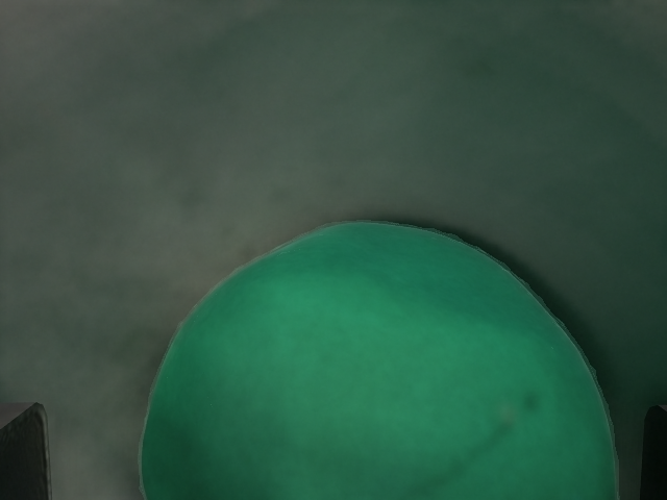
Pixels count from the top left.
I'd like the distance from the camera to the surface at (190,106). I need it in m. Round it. 0.11 m.
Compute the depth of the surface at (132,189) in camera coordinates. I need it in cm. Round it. 11 cm.
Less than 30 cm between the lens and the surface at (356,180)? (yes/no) Yes.
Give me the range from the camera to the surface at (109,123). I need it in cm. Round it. 10 cm.
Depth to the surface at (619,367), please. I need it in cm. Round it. 11 cm.
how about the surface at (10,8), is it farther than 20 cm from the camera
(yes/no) No.
